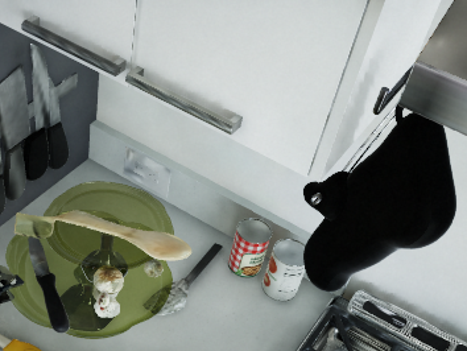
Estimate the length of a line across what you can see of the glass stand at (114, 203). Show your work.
True size ~ 19.4 cm
Edges: (59, 196), (166, 211)
Size in the image = sqrt((166 - 59)**2 + (211 - 196)**2) = 108 px
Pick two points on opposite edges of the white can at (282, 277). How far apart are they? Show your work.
True size ~ 13.2 cm
Edges: (275, 300), (295, 240)
Size in the image = sqrt((295 - 275)**2 + (300 - 240)**2) = 63 px
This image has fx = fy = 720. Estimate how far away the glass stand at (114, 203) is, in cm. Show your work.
Distance = focal length * true size / size in the image = 720 * 19.4 / 108 = 129.3 cm
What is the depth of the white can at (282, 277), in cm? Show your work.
Distance = focal length * true size / size in the image = 720 * 13.2 / 63 = 150.9 cm
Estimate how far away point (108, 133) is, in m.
1.631
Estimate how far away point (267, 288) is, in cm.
147.8
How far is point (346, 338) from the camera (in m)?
1.376
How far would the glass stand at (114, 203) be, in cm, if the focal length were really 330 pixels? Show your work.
Distance = focal length * true size / size in the image = 330 * 19.4 / 108 = 59.3 cm
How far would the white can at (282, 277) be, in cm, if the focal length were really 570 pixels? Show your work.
Distance = focal length * true size / size in the image = 570 * 13.2 / 63 = 119.4 cm
